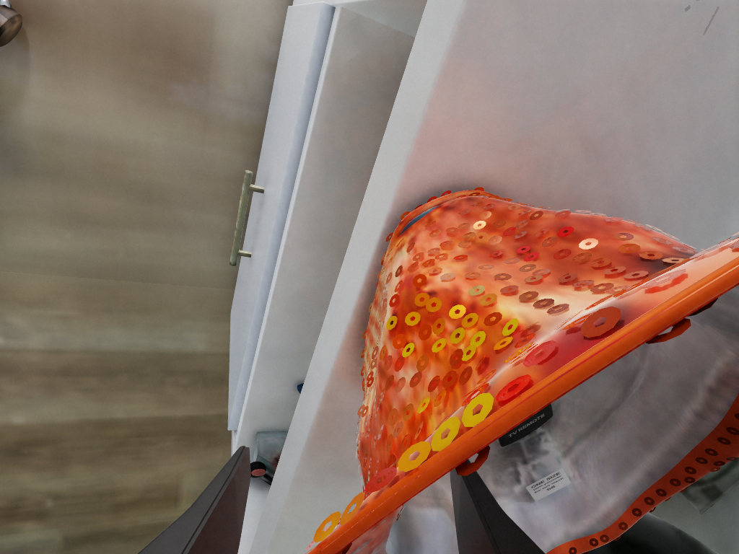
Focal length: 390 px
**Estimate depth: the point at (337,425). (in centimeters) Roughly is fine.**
23 centimeters

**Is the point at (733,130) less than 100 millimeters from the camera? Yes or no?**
no

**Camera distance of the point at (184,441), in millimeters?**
1060 millimeters

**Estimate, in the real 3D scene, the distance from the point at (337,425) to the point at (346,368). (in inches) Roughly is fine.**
2 inches

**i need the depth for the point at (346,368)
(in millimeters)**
202 millimeters

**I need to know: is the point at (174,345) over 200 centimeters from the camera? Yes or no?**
no

